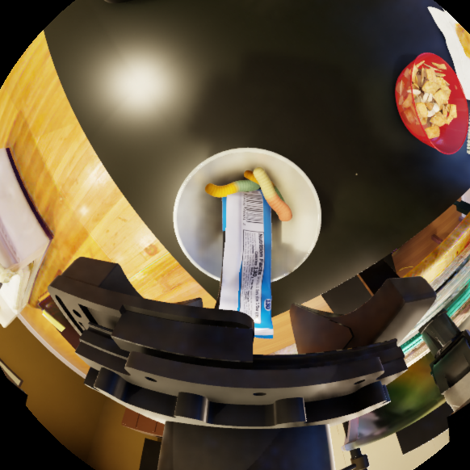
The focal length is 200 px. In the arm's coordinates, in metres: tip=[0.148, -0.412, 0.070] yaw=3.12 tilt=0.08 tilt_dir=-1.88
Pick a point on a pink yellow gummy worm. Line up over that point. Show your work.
Pink yellow gummy worm: pixel (282, 209)
Where the gripper would land: (246, 295)
Gap right in the image ≈ 0.028 m
Gap up in the image ≈ 0.066 m
Image right, in the arm's axes = (cos(yaw), sin(yaw)) = (cos(3.12), sin(3.12)) = (-1.000, 0.022)
Image up, in the arm's axes = (-sin(yaw), cos(yaw)) = (-0.022, -1.000)
Move = gap right × image right + gap up × image up = 0.028 × (-1.000, 0.022) + 0.066 × (-0.022, -1.000) = (-0.029, -0.065) m
Goal = tip + move = (0.148, -0.412) + (-0.029, -0.065) = (0.119, -0.477) m
Length of the move = √((-0.029)² + (-0.065)²) = 0.071 m
Already lined up (within 0.02 m)? 0.071 ≥ 0.02, so no
